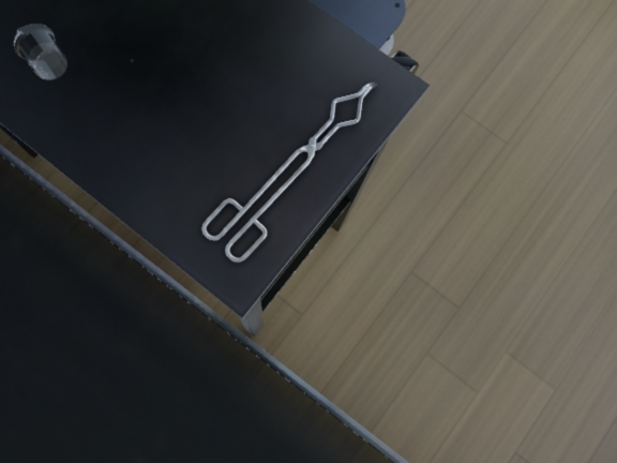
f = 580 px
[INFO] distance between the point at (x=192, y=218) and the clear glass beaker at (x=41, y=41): 0.31 m.
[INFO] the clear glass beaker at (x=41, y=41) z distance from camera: 0.75 m.
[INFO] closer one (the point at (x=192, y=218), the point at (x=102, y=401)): The point at (x=192, y=218).
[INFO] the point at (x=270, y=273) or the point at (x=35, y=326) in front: The point at (x=270, y=273).
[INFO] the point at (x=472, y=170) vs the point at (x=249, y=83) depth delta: 0.79 m.
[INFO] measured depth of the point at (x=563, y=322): 1.50 m.
